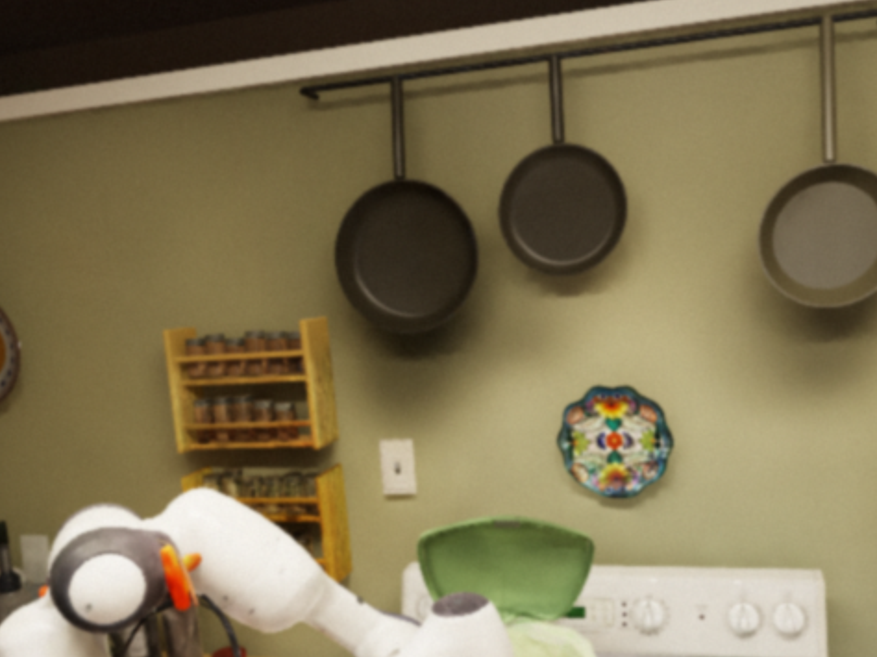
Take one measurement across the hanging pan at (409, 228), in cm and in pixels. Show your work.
Actual size ≈ 21.9 cm
Edges: (364, 192), (475, 231)
Size in the image = √((475 - 364)² + (231 - 192)²) = 118 px
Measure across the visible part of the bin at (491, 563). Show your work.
Actual size ≈ 27.1 cm
Edges: (420, 569), (590, 569)
Size in the image = 590 - 420 = 170 px
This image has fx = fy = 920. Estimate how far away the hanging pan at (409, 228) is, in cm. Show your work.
Distance from the camera = focal length × actual size / size in the image = 920 × 21.9 / 118 = 170.7 cm
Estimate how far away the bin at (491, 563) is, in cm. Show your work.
Distance from the camera = focal length × actual size / size in the image = 920 × 27.1 / 170 = 146.7 cm
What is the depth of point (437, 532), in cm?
142.0
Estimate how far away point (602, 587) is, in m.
1.67
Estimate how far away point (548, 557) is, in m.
1.47
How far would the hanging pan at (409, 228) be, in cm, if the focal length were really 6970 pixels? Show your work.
Distance from the camera = focal length × actual size / size in the image = 6970 × 21.9 / 118 = 1293.6 cm
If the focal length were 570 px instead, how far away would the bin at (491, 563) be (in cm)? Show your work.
Distance from the camera = focal length × actual size / size in the image = 570 × 27.1 / 170 = 90.9 cm
